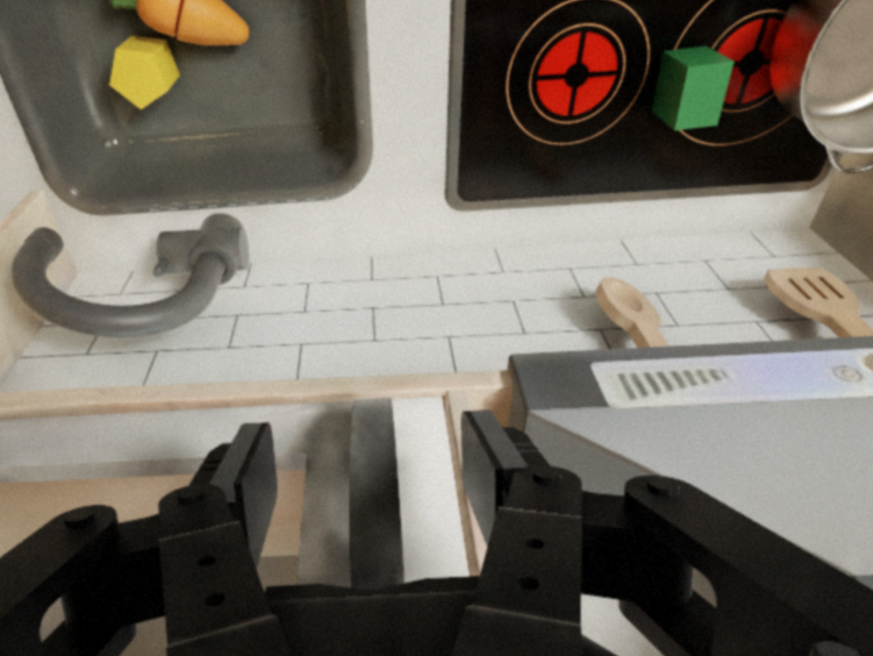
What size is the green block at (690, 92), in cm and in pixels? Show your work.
Actual size ~ 5.3 cm
Edge pixels: (684, 128), (700, 46)
Size in the image = sqrt((700 - 684)**2 + (128 - 46)**2) = 84 px
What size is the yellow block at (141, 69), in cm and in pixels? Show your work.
Actual size ~ 5.3 cm
Edge pixels: (122, 95), (165, 39)
Size in the image = sqrt((165 - 122)**2 + (95 - 39)**2) = 71 px
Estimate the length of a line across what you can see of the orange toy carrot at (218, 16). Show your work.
Actual size ~ 4.5 cm
Edge pixels: (179, 8), (245, 23)
Size in the image = sqrt((245 - 179)**2 + (23 - 8)**2) = 68 px
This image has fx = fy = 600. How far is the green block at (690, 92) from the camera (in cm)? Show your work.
Distance from the camera = focal length * actual size / size in the image = 600 * 5.3 / 84 = 37.9 cm
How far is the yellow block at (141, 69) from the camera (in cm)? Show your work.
Distance from the camera = focal length * actual size / size in the image = 600 * 5.3 / 71 = 44.8 cm
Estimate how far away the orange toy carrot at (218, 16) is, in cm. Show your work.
Distance from the camera = focal length * actual size / size in the image = 600 * 4.5 / 68 = 39.7 cm
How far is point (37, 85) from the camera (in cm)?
40.9
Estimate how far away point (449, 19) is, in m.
0.378
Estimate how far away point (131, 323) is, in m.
0.358
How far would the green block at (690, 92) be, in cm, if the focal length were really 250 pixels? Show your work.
Distance from the camera = focal length * actual size / size in the image = 250 * 5.3 / 84 = 15.8 cm
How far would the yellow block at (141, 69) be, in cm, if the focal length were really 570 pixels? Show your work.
Distance from the camera = focal length * actual size / size in the image = 570 * 5.3 / 71 = 42.5 cm
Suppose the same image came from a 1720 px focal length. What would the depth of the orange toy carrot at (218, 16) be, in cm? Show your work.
Distance from the camera = focal length * actual size / size in the image = 1720 * 4.5 / 68 = 113.8 cm
